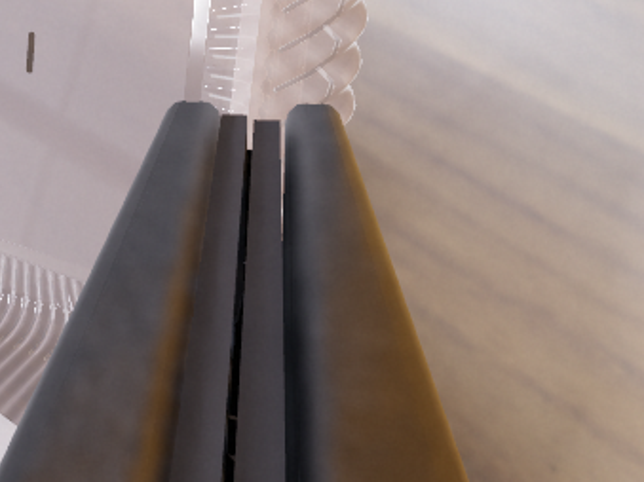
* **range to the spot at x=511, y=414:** 7.3 inches
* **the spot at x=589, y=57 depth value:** 6.6 inches
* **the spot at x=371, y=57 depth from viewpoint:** 7.3 inches
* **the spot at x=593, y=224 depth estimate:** 6.8 inches
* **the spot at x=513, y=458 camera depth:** 7.4 inches
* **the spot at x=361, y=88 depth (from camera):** 7.3 inches
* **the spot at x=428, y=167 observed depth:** 7.2 inches
